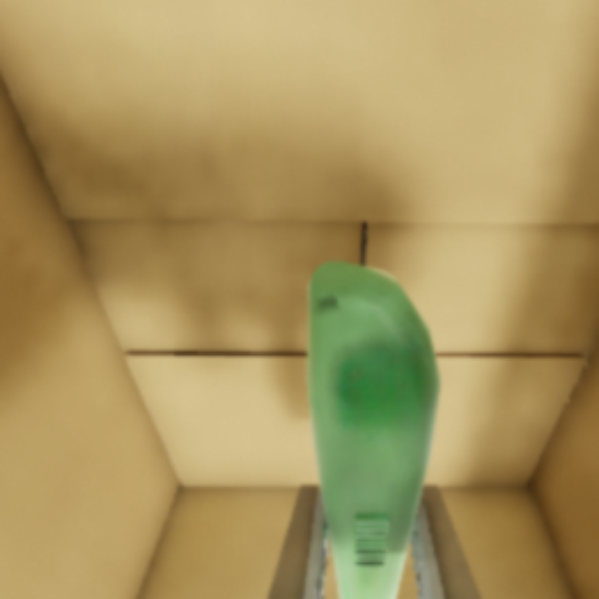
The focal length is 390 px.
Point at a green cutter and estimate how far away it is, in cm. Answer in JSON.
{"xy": [372, 476], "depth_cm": 7.3}
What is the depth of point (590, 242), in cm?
15.6
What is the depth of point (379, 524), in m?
0.08
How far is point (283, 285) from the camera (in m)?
0.17
